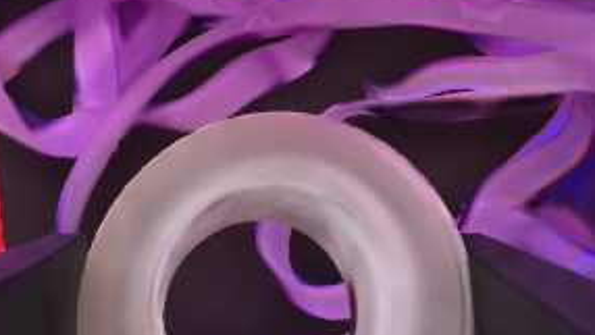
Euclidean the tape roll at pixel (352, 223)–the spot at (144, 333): 0.029 m
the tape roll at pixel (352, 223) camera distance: 0.099 m
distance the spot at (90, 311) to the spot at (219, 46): 0.076 m
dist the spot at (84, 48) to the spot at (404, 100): 0.066 m
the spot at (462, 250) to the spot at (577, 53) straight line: 0.071 m
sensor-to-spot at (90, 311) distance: 0.095 m
